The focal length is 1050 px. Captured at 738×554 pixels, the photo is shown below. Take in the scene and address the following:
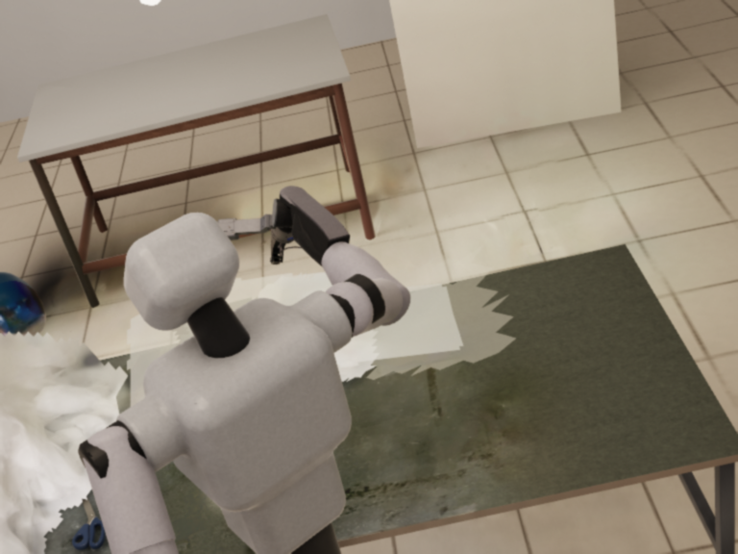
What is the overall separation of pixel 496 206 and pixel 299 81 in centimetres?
95.0

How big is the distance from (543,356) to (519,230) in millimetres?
1744

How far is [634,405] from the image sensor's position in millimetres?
2123

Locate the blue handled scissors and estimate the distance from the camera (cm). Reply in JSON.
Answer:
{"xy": [85, 533], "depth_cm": 210.8}

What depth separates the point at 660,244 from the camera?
12.290ft

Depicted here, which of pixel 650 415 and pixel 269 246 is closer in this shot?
pixel 650 415

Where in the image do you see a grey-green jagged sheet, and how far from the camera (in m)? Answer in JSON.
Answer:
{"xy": [466, 302], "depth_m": 2.514}

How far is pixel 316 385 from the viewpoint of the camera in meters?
1.571

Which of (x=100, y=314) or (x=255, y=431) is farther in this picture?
(x=100, y=314)

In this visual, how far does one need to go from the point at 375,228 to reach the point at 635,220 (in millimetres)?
1015

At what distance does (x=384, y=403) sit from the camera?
89.63 inches

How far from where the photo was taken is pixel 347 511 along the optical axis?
6.686 feet

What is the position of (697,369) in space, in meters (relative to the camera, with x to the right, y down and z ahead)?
(0.678, 0.192, 2.174)

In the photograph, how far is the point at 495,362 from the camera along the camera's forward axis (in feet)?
7.607

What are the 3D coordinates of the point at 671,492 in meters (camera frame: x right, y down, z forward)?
(0.807, 0.576, 2.807)

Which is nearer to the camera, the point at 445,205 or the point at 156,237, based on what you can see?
the point at 156,237

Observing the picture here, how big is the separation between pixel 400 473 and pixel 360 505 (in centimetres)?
10.6

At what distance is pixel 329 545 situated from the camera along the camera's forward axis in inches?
69.86

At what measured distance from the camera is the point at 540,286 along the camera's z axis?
2517 mm
